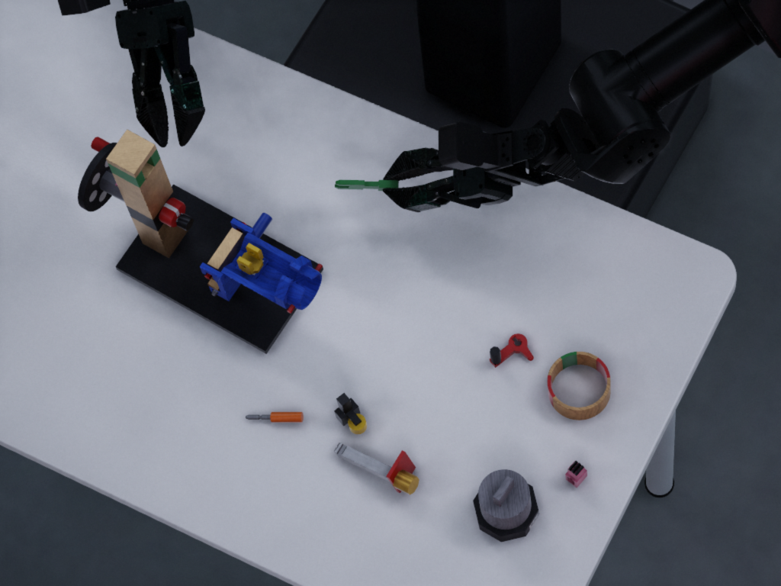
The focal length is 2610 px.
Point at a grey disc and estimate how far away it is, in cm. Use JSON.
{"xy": [515, 501], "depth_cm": 301.4}
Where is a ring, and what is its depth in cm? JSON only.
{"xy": [591, 358], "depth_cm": 311.0}
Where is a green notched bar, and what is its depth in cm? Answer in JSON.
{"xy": [374, 185], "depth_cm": 318.0}
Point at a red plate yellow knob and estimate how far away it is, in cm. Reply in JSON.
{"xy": [398, 474], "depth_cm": 306.9}
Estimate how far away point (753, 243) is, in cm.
402.5
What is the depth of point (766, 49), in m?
4.147
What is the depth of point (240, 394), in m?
3.165
